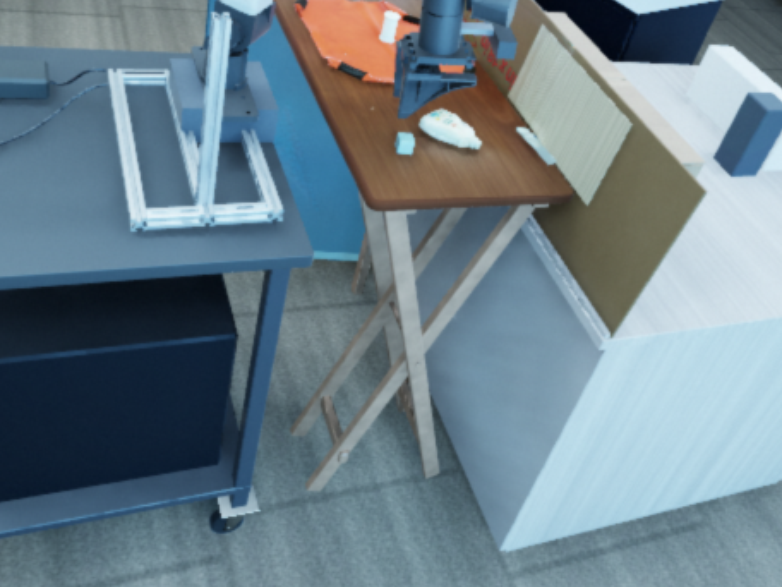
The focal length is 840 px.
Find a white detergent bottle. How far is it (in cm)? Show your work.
Position in the image: (451, 127)
Edge pixels: (423, 115), (480, 144)
Apparent size = √((480 - 423)² + (144 - 115)²) = 64 px
Actual size ≈ 9.9 cm
Distance = focal length · actual size / apparent size = 840 · 9.9 / 64 = 129.9 cm
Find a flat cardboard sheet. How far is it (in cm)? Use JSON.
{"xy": [602, 241], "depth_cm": 123.6}
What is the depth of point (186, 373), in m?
1.272
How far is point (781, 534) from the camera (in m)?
1.842
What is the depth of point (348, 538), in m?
1.574
